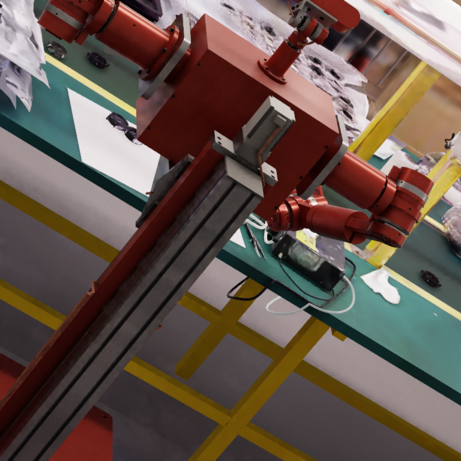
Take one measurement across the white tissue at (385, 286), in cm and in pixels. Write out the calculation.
Actual size ≈ 9.5 cm
Edges: (371, 271), (399, 300)
Size in the image = √((399 − 371)² + (300 − 271)²) = 40 px
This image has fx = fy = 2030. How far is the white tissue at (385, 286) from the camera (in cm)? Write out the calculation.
Depth = focal length × actual size ÷ size in the image = 2030 × 9.5 ÷ 40 = 482.1 cm
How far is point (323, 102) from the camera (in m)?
3.87
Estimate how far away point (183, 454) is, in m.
5.06
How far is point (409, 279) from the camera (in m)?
4.82
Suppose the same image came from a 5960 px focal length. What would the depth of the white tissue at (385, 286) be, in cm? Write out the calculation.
Depth = focal length × actual size ÷ size in the image = 5960 × 9.5 ÷ 40 = 1415.5 cm
